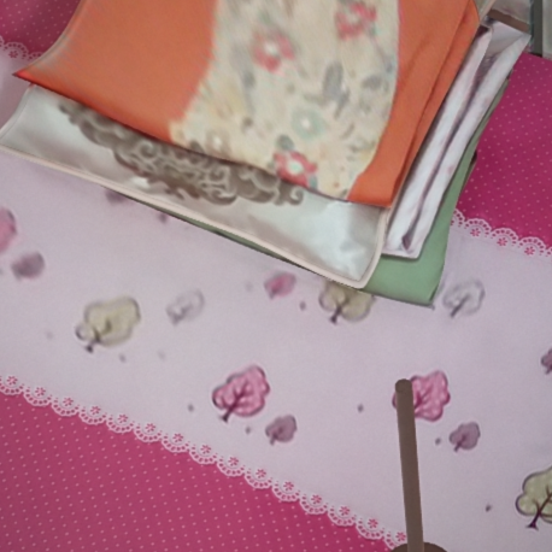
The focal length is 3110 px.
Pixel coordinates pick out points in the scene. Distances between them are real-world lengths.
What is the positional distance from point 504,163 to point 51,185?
0.60 meters

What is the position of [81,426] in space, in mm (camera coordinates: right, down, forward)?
(-246, 190, 3935)

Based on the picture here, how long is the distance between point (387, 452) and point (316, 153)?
38.6cm

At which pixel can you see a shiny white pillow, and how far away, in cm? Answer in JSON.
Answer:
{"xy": [87, 139], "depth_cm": 393.9}

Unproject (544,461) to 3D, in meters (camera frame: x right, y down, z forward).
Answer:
(0.332, 0.229, 3.855)

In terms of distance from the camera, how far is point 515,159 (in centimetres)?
409.1

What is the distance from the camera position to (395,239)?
3.90 metres

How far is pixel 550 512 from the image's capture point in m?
3.82

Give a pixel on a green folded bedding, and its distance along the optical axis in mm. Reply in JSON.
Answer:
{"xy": [423, 286], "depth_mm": 3976}

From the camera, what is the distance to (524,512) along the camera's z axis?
3822mm

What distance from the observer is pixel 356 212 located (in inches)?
151.70

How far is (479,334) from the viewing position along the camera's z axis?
396.3 centimetres

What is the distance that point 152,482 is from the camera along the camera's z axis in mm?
3880

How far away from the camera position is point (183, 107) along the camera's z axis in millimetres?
3864

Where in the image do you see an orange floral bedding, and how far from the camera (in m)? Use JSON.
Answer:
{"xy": [276, 51], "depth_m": 3.862}

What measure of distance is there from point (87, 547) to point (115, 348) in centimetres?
28.9

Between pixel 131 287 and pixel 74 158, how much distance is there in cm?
19.3
